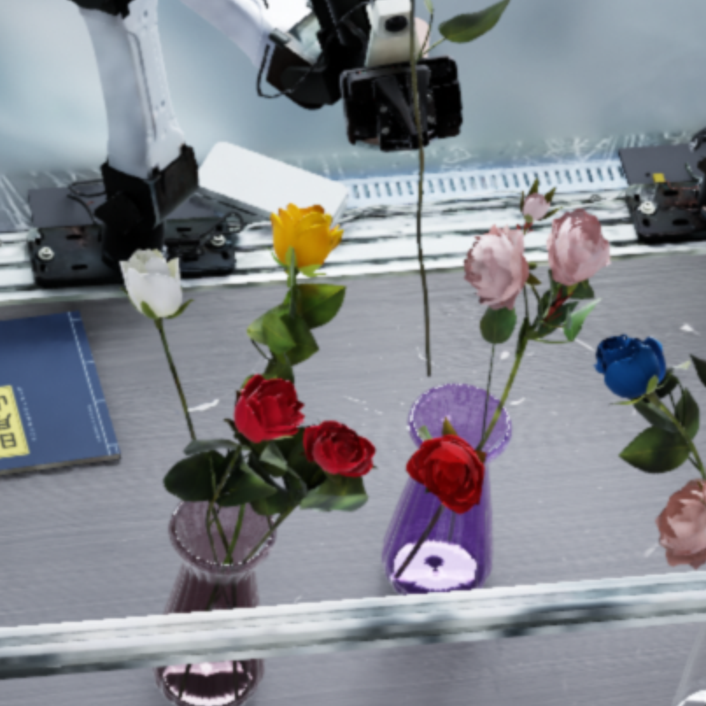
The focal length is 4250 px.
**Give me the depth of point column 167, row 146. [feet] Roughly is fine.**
13 feet

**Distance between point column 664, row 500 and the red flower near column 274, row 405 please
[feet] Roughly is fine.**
2 feet

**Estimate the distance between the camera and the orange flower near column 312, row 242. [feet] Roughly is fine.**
12 feet

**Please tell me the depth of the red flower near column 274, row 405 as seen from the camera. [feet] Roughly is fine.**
11 feet

